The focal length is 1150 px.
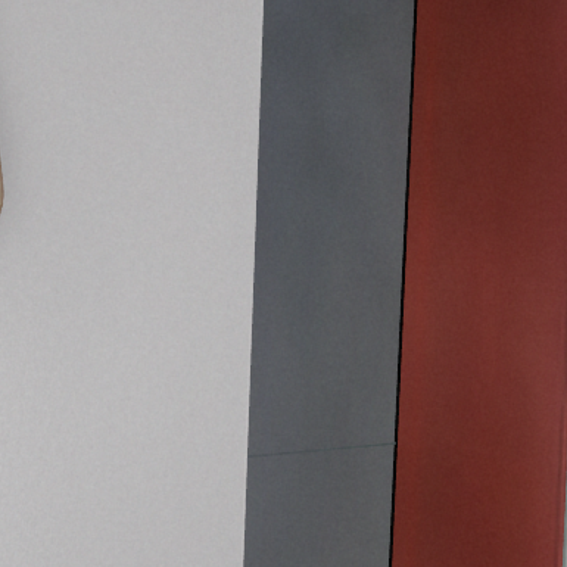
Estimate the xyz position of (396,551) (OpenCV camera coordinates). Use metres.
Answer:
(0.205, 0.486, 2.083)

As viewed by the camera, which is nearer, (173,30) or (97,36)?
(97,36)

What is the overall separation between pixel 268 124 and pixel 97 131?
1.422 meters

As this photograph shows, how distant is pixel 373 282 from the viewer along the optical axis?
1.991 meters

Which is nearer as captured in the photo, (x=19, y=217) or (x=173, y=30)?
(x=19, y=217)

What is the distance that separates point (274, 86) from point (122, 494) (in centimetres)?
145.2

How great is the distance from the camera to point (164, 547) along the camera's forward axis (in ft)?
1.146

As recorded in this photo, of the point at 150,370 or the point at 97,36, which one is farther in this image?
the point at 150,370

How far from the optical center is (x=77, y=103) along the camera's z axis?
12.42 inches

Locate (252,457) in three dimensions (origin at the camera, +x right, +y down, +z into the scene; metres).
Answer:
(-0.046, 0.261, 1.716)

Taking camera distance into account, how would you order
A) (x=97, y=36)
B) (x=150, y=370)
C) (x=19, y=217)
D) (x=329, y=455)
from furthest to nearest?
1. (x=329, y=455)
2. (x=150, y=370)
3. (x=97, y=36)
4. (x=19, y=217)

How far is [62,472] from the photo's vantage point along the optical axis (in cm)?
31.4

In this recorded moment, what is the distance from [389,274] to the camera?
2036mm

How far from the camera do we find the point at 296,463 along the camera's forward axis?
1.814 m

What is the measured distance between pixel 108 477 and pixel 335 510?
161.9 cm

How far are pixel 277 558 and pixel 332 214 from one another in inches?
21.92

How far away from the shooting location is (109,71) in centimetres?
32.5

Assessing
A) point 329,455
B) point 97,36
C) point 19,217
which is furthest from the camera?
point 329,455

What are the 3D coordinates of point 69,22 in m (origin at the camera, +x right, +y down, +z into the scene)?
(-0.058, -0.071, 0.313)

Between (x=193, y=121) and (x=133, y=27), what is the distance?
0.037 meters

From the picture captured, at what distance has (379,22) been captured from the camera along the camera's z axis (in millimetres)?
1985

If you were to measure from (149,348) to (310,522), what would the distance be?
155.3 centimetres

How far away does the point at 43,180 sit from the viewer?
30.6cm
